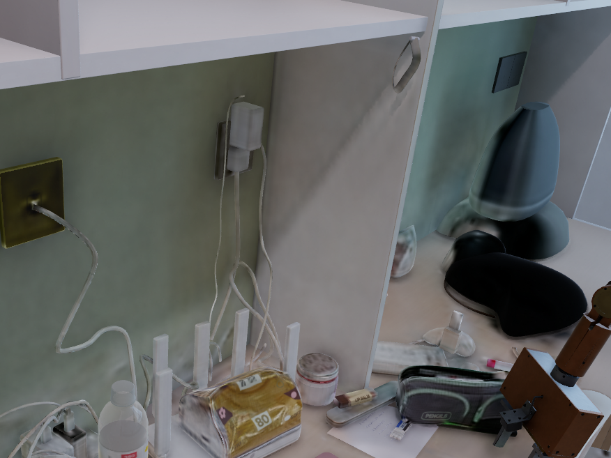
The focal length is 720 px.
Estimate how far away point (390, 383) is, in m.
1.288
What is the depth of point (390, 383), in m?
1.286
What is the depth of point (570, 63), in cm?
197.6
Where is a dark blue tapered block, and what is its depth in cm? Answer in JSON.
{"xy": [522, 176], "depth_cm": 173.0}
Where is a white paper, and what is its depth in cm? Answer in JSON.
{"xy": [381, 424], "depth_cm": 120.3}
